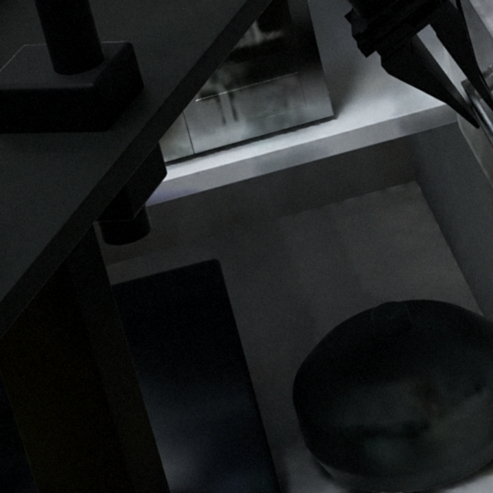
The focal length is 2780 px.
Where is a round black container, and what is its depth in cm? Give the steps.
Location: (440, 392)
Edge pixels: (385, 301), (432, 488)
Size in pixels = √((432 - 385)² + (488 - 301)²) = 193 px
Real size ≈ 16.9 cm
Distance from the camera = focal length · real size / size in pixels = 2780 · 16.9 / 193 = 243.4 cm
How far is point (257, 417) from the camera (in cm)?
243.4
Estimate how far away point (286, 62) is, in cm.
223.4
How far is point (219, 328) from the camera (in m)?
2.471
